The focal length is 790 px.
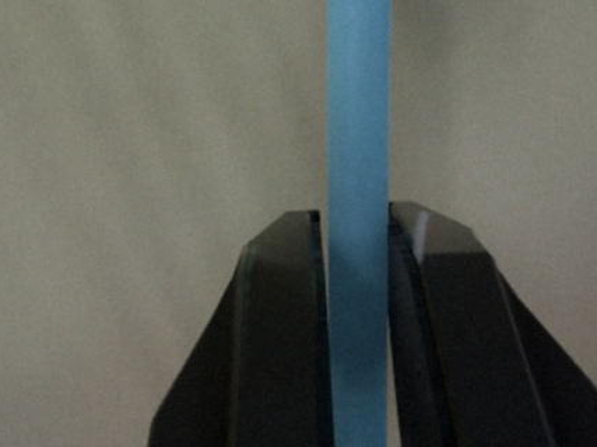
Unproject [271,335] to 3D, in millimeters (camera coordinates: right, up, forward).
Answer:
(-2, -10, 70)

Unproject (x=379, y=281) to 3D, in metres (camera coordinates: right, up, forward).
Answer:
(0.010, -0.007, 0.096)

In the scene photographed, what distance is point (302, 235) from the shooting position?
0.092 meters

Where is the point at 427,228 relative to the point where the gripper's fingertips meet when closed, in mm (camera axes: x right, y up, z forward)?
(7, 0, -21)

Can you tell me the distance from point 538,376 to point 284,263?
2.7cm

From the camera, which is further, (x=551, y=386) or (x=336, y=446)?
(x=336, y=446)

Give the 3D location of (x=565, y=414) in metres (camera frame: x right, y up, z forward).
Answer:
(0.023, -0.017, 0.069)

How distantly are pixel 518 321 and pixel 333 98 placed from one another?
0.109 feet

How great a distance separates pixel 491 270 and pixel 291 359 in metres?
0.021

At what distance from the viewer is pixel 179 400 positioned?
73 millimetres

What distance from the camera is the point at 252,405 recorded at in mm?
64

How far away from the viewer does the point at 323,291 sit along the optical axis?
0.077 metres

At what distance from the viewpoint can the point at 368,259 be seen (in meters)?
0.095

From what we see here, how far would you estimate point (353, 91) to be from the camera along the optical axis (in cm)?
9.1

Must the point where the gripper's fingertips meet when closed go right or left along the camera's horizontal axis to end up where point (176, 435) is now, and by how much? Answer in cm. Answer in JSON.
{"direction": "left", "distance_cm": 1.8}

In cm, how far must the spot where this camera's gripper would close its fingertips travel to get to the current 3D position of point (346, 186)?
1.7

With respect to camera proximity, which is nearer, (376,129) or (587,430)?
(587,430)

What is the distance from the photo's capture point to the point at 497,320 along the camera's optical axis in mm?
69

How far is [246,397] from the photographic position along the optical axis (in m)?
0.065

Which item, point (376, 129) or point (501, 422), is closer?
point (501, 422)

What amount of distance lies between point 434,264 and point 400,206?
2.7 centimetres

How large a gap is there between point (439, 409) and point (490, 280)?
0.016m

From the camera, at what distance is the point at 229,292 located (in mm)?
85

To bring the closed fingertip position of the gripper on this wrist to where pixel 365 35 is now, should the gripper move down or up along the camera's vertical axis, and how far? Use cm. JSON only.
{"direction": "up", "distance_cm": 2.2}
